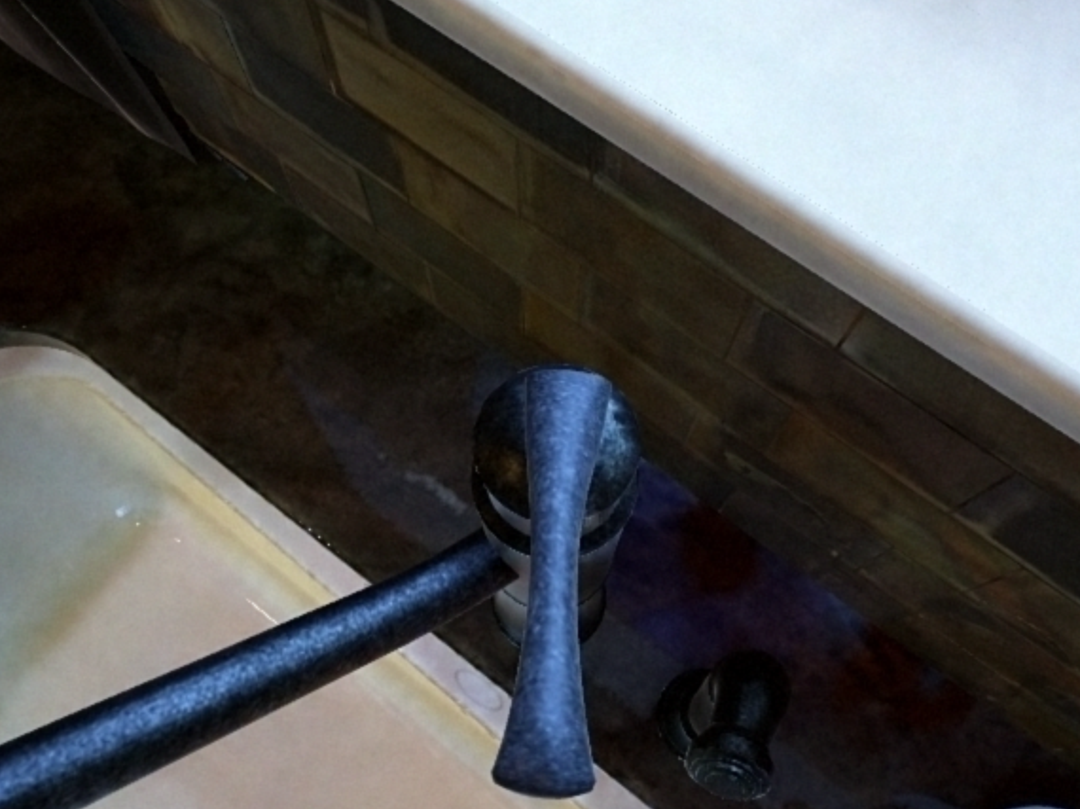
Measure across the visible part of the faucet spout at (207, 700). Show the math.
Actual size ≈ 2.1 cm
Edges: (188, 663), (225, 735)
Size in the image = √((225 − 188)² + (735 − 663)²) = 81 px
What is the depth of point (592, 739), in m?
0.432
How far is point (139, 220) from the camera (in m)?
0.510
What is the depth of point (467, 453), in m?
0.471
